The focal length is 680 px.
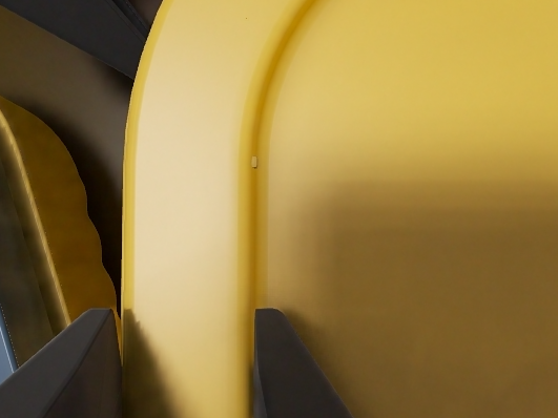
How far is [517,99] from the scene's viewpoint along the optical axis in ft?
0.293

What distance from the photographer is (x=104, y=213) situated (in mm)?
217

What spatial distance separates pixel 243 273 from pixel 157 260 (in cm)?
1.1

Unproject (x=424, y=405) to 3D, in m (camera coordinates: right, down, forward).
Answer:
(0.018, 0.025, 0.087)

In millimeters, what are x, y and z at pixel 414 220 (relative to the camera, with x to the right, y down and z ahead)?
(17, 1, 88)

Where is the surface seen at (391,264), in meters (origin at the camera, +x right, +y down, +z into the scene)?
(0.014, 0.007, 0.088)

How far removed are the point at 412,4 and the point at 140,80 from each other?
3.7cm

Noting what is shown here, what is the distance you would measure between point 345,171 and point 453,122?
15 mm

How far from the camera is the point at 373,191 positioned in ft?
0.290

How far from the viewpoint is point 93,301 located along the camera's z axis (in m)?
0.181

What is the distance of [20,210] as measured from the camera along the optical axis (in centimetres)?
15.0

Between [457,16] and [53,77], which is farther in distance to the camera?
[53,77]

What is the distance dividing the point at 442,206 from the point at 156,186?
37 millimetres

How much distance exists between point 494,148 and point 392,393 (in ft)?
0.112

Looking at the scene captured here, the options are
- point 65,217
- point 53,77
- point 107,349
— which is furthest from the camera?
point 53,77

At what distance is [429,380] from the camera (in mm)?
87

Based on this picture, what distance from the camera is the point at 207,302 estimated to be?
0.274ft

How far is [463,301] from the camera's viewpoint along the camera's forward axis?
88 millimetres

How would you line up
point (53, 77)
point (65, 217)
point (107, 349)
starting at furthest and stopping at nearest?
point (53, 77)
point (65, 217)
point (107, 349)

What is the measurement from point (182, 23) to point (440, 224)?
42mm

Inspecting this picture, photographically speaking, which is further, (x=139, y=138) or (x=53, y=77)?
(x=53, y=77)

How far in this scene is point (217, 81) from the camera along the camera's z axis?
85 millimetres
